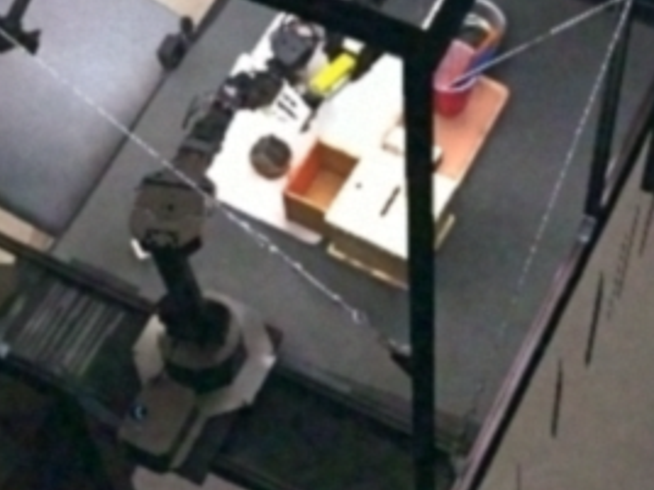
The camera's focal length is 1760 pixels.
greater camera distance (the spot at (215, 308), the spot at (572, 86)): The spot at (572, 86)
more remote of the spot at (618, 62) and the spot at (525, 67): The spot at (525, 67)
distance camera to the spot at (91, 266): 9.2 feet
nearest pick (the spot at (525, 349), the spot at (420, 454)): The spot at (420, 454)
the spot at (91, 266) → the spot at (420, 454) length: 2.6 feet
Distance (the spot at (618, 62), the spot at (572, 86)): 1.8 feet
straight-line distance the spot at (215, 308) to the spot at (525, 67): 2.4 feet
